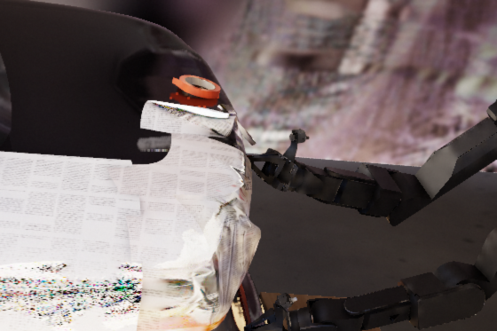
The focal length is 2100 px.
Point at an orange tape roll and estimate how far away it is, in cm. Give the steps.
Position in the image: (212, 89)
Opposite edges: (172, 79), (220, 91)
Apparent span = √((220 − 172)² + (91 − 79)²) = 49 px
True span ≈ 11.5 cm
Depth = focal length × true span / apparent span = 2100 × 11.5 / 49 = 492.9 cm
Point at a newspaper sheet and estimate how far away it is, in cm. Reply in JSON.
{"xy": [170, 301], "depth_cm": 426.5}
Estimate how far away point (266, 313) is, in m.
4.611
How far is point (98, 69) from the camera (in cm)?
495.4
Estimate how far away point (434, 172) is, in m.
5.052
